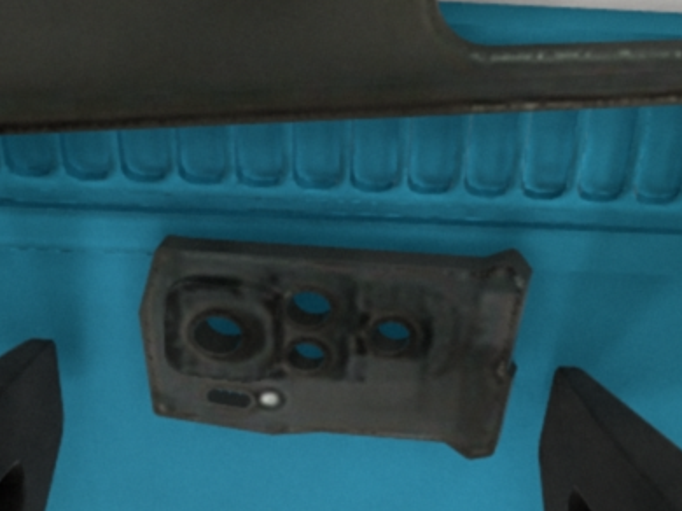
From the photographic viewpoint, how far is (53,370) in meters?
0.114

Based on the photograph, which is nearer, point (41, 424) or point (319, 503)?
point (41, 424)

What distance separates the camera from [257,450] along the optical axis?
13.1 centimetres

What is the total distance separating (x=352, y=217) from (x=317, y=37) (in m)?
0.023

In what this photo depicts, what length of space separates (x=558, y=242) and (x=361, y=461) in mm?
43

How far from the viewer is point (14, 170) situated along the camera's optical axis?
107mm

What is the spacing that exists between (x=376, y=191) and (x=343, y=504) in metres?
0.051

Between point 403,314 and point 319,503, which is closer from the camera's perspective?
point 403,314

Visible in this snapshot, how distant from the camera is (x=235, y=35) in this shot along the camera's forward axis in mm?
96

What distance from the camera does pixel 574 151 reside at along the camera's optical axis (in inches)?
4.06

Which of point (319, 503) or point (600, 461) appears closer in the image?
point (600, 461)

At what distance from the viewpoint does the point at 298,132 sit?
0.342ft

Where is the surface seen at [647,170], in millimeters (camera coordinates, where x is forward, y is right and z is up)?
(106, 34, 9)

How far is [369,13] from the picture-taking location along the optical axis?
0.309 feet

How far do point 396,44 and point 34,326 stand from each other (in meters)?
0.058

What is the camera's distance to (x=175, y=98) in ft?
0.324

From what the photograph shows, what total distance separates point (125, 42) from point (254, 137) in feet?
0.056

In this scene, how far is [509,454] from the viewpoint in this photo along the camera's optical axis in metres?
0.130

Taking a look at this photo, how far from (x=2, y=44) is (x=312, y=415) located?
0.058 metres

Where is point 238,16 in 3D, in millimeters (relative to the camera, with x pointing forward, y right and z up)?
(95, -10, 24)

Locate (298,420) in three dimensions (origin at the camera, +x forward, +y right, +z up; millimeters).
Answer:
(125, -5, -21)
